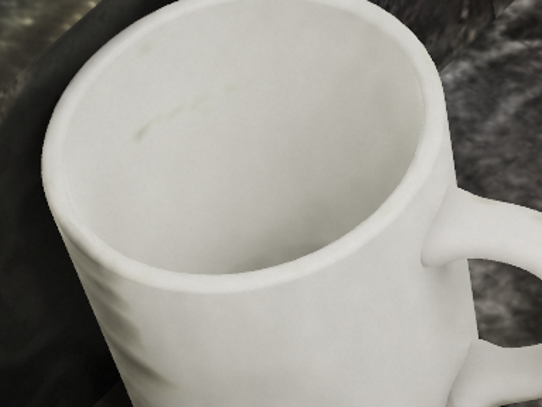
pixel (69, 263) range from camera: 58.4 centimetres
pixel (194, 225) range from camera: 60.0 centimetres
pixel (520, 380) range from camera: 55.8 centimetres
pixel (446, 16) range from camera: 65.0 centimetres
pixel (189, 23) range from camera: 56.3 centimetres
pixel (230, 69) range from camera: 57.5 centimetres
